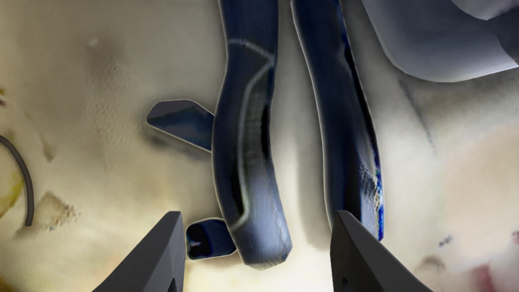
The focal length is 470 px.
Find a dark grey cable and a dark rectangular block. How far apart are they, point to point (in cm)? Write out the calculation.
Dark grey cable: pixel (29, 221), depth ≈ 18.4 cm
Dark rectangular block: pixel (165, 118), depth ≈ 18.1 cm
Offset across the image ≈ 6.8 cm
Depth offset = 18.4 - 18.1 = 0.3 cm
Total distance = √(offset across the image² + depth offset²) = √(6.8² + 0.3²) = 6.8 cm
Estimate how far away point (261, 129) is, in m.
0.167
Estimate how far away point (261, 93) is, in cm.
16.9
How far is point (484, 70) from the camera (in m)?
0.152
